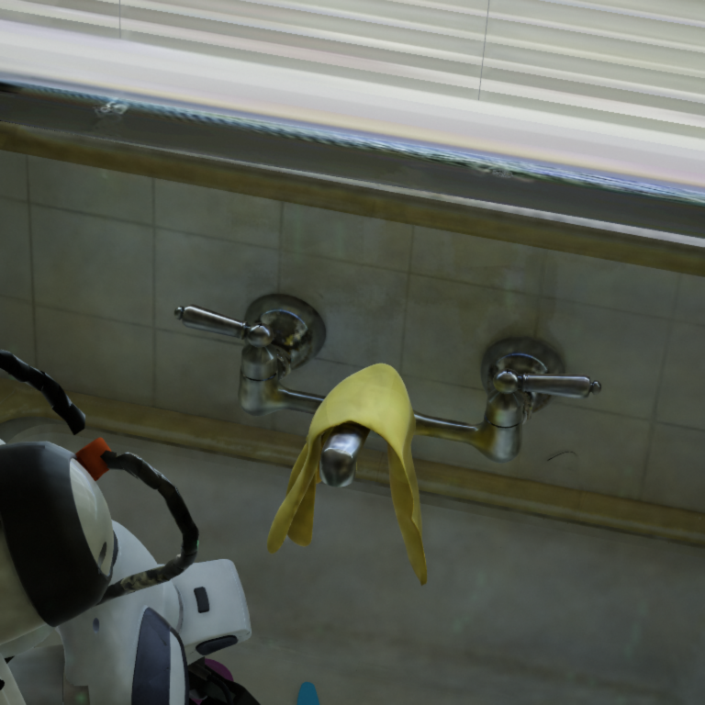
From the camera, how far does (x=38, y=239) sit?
1.950 metres

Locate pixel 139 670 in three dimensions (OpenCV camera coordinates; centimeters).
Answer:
(-14.9, 22.3, 161.3)

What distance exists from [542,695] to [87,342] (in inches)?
19.96

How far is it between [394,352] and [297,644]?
11.79 inches

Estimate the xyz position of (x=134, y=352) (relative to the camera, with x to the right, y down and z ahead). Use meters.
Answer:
(-0.190, 0.000, 2.007)

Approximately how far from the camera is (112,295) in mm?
1971

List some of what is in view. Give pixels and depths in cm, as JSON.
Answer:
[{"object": "faucet handle", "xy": [197, 315], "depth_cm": 184.6}, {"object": "yellow glove", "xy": [395, 417], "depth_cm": 175.5}, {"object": "faucet spout", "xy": [341, 445], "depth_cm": 171.6}]

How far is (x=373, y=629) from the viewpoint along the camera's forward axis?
2039mm

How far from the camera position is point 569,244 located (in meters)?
1.828

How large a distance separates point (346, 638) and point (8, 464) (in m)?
0.843

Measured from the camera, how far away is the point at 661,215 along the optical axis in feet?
5.852

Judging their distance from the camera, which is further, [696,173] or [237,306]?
[237,306]

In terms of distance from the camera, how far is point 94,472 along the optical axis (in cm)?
129.2

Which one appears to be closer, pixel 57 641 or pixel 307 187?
pixel 307 187

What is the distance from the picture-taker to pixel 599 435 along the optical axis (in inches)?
76.59

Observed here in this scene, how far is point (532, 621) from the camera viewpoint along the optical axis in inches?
79.18

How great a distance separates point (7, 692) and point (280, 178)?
756 mm

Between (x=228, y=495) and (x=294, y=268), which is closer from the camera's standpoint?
(x=294, y=268)
